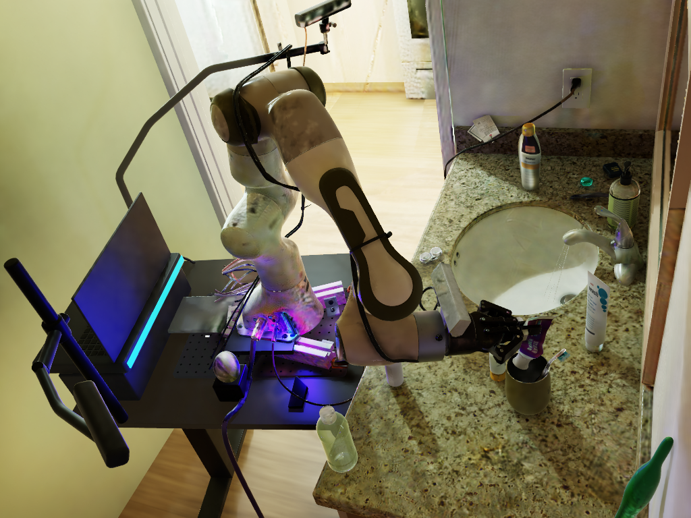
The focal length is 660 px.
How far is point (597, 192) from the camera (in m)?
1.711
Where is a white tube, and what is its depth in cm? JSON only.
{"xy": [594, 304], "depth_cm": 128.3}
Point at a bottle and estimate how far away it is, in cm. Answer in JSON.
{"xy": [531, 181], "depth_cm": 178.6}
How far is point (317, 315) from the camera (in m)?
1.641
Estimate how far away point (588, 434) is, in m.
1.220
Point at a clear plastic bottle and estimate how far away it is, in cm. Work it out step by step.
Position in the image: (335, 448)
Edge pixels: (322, 448), (352, 437)
Span in the image = √((352 - 322)² + (448 - 437)²) = 32 px
Real span ≈ 5.7 cm
Distance = focal length · real span / span in the image = 660 · 5.7 / 32 = 117.6 cm
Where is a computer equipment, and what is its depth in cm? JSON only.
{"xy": [100, 319], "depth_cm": 150.9}
